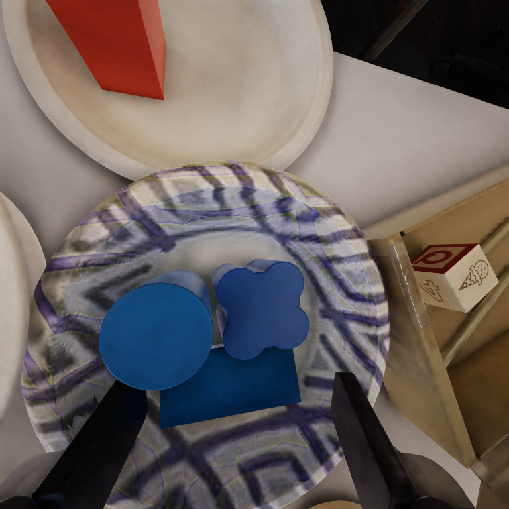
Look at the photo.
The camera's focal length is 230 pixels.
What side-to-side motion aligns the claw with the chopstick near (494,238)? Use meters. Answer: 0.18 meters to the right.
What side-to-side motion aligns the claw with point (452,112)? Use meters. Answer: 0.15 meters to the right.
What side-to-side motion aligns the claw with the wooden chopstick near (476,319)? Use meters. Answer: 0.16 meters to the right.
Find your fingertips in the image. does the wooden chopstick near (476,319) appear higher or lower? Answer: Higher.
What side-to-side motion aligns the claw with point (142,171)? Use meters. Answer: 0.05 meters to the left.
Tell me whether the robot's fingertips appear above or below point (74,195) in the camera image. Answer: Below.
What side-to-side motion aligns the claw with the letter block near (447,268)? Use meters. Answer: 0.11 meters to the right.
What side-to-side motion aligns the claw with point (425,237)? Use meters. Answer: 0.12 meters to the right.
